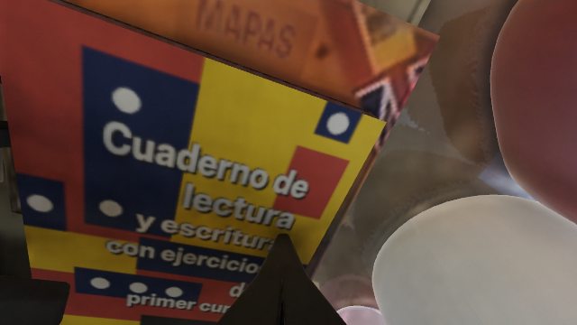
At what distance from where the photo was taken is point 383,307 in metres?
0.181

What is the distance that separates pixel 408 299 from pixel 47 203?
194mm

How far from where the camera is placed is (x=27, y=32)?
0.206 ft

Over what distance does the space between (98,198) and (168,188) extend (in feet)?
0.084

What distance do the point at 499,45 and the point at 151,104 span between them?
0.567 feet

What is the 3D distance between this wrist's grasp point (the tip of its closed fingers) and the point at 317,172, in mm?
40

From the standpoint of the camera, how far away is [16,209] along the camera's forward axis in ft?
0.574

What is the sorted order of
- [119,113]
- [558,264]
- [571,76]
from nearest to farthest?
[119,113] < [571,76] < [558,264]

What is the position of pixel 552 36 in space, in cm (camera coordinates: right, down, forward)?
(11.3, -5.4, 10.1)

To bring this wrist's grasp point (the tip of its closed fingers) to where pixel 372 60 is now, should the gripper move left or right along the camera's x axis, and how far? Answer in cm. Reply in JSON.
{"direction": "right", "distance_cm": 3.3}

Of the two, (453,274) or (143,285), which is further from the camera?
(453,274)

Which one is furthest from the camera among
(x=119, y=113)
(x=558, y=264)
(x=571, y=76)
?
(x=558, y=264)

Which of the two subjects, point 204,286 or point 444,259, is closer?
point 204,286

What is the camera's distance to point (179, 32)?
3.03 inches

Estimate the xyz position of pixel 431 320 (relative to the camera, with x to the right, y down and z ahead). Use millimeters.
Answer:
(82, 90, 136)

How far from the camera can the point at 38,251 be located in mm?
96

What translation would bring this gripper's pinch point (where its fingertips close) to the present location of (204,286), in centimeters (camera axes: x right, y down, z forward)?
(-3.9, 2.3, 0.7)

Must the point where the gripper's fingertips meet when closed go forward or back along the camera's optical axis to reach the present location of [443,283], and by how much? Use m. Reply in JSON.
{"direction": "forward", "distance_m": 0.032}

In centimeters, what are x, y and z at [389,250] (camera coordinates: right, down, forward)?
(7.8, 6.8, 18.4)

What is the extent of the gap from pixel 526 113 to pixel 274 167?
13.7 cm

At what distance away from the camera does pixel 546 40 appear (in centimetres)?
10.4

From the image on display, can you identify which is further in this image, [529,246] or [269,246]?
[529,246]

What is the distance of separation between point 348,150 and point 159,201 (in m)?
0.075

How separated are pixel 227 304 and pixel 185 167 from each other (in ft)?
0.271

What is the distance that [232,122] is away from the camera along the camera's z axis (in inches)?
3.12

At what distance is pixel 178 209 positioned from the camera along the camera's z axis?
3.68 inches

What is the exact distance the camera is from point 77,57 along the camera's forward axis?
6.6 cm
